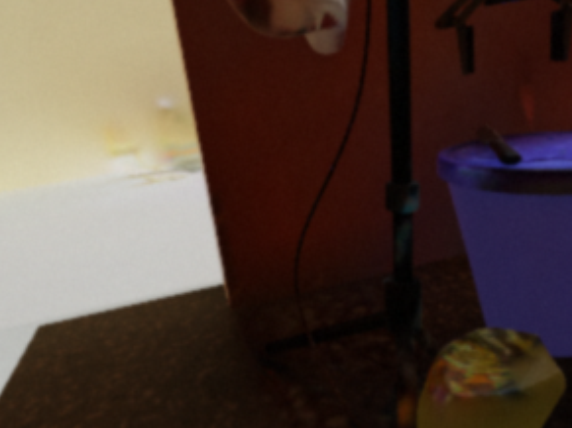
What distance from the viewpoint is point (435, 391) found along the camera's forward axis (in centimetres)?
30.8

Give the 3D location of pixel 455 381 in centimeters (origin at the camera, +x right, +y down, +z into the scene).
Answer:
(11.8, 11.7, 30.7)

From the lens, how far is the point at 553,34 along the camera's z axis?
455 millimetres

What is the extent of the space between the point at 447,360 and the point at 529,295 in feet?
0.613

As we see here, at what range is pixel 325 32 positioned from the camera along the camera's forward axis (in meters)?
0.504

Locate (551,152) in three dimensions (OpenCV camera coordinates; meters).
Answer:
(0.276, -0.064, 0.453)

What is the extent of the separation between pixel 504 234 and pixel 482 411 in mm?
209

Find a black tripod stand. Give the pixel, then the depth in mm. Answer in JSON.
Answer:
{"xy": [400, 317], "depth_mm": 390}

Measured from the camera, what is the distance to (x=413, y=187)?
357mm

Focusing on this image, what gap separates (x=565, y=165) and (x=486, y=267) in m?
0.143

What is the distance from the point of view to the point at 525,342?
342 millimetres

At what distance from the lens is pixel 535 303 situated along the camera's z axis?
45.9 centimetres

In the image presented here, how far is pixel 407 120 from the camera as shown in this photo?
0.345 meters

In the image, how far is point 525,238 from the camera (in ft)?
1.406

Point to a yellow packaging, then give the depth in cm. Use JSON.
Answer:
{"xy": [462, 411], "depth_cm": 29.1}
